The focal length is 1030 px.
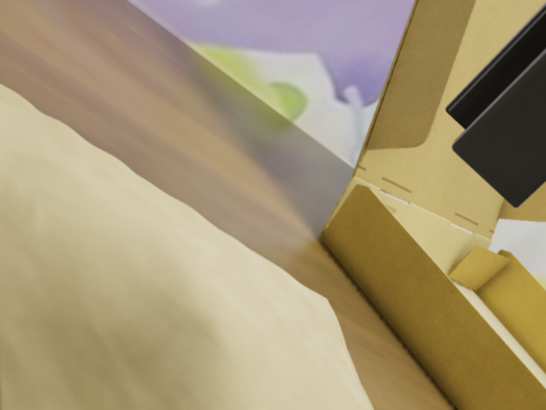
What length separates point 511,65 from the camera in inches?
13.20

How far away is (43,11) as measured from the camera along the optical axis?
54.2 cm

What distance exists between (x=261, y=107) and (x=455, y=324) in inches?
10.64

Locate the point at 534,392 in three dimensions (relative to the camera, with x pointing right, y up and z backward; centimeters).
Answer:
(12.9, -9.3, -51.5)

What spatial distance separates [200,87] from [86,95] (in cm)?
18.3

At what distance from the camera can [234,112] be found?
68.2 centimetres

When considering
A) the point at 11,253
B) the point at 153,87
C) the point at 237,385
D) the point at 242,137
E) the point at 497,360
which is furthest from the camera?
the point at 242,137

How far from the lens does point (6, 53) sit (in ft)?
1.49

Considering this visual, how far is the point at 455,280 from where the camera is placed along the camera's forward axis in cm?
76.2

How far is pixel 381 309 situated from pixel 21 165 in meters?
0.26

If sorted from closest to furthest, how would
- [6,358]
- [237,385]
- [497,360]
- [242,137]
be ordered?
[6,358], [237,385], [497,360], [242,137]

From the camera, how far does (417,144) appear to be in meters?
0.57

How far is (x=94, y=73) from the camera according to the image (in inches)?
20.63

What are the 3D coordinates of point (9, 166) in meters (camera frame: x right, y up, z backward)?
(-0.090, 0.013, -0.351)

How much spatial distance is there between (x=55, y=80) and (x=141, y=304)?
0.543 feet

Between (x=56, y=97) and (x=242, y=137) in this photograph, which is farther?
(x=242, y=137)

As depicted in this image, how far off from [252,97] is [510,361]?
0.31 m

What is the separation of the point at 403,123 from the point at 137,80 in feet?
0.49

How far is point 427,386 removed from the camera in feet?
1.74

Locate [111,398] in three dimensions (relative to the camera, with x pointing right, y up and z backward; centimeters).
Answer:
(-4.4, -5.3, -28.2)

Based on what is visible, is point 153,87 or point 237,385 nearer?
point 237,385

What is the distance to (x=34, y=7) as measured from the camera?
0.54m

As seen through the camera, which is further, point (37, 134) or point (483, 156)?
point (37, 134)
